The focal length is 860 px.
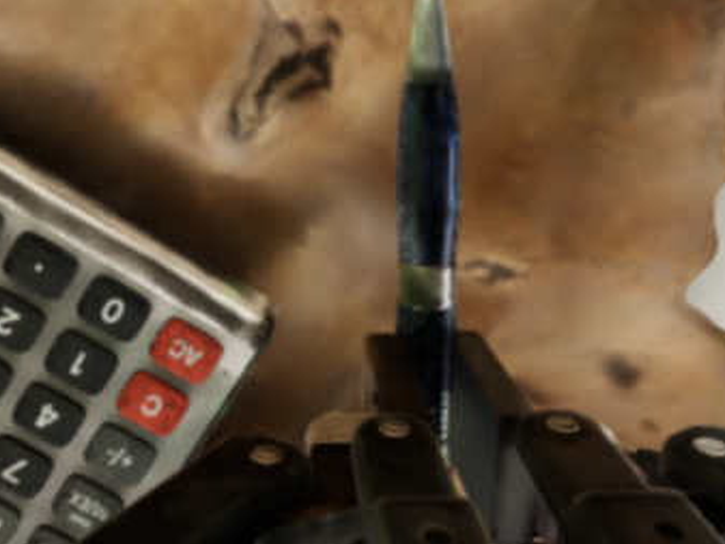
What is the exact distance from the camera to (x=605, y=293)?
190mm

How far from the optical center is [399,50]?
0.177m

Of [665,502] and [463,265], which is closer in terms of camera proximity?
[665,502]

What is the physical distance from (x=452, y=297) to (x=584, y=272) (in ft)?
0.151

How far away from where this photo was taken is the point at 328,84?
0.568 feet

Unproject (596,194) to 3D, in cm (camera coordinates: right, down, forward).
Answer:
(5.0, -1.7, 18.9)

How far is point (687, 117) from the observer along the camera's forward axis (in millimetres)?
178

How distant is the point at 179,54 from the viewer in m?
0.171

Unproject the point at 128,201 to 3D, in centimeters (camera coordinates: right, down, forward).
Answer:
(-5.7, -1.7, 20.3)

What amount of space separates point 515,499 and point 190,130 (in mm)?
97

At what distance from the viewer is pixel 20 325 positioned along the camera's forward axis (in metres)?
0.178

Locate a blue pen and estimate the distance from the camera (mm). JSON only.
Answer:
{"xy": [427, 323], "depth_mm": 156}

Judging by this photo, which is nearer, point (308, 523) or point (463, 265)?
point (308, 523)

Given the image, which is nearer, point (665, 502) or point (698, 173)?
point (665, 502)

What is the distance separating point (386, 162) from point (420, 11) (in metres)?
0.052

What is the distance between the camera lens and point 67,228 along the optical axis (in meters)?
0.176

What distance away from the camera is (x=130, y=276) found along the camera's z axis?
18.0cm

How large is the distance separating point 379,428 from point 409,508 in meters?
0.025
